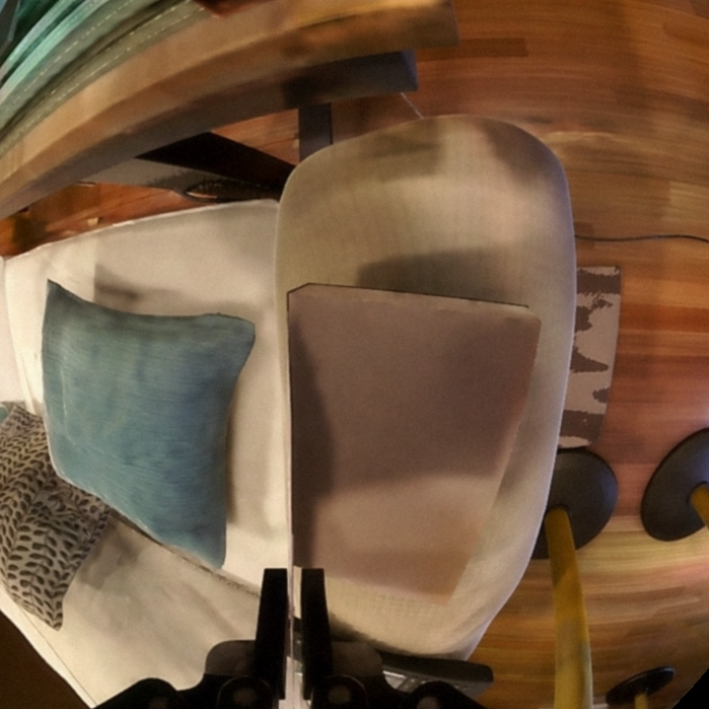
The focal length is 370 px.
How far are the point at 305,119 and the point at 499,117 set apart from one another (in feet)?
1.437

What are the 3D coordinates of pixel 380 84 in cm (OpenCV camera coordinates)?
(1.8, -13.3, 14.8)

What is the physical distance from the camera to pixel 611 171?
609 mm

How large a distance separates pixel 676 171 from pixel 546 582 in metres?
1.167

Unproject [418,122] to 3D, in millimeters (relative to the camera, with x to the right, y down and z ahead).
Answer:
(37, -117, 160)

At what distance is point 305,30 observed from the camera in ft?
0.294

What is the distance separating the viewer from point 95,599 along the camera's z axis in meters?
0.494

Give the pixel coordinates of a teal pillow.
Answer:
[156,433]

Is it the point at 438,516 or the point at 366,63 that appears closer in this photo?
the point at 366,63

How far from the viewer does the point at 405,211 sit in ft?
0.566

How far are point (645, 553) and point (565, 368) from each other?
1151mm

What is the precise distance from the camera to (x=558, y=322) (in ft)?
0.592

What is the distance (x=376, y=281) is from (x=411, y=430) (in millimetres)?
78

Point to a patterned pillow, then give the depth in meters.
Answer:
(19, 533), 0.397 meters

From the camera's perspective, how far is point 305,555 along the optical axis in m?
0.196

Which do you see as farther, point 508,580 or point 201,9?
point 508,580

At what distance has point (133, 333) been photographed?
34.7 centimetres

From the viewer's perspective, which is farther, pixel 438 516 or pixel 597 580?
pixel 597 580

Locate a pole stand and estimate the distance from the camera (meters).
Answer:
[669, 493], 0.687 meters

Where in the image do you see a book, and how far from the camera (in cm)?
[405,372], 14.3 cm

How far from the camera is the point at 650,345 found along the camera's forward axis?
0.674 meters
